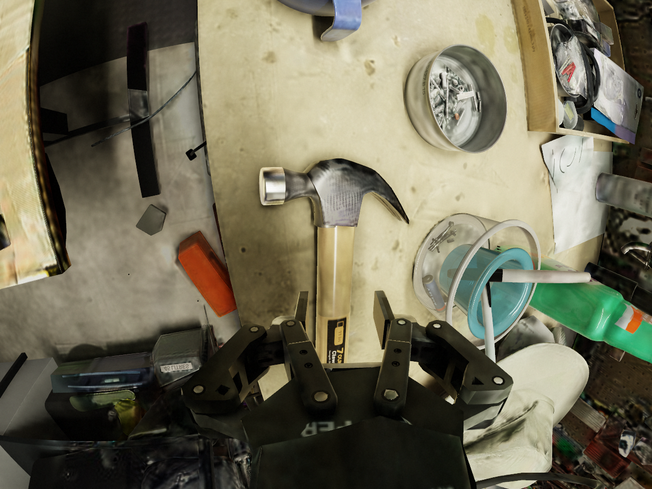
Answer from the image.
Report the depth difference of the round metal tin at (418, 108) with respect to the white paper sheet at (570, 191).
Close to -116 mm.
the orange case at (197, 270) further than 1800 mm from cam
no
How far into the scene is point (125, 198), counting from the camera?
The depth is 933 mm.
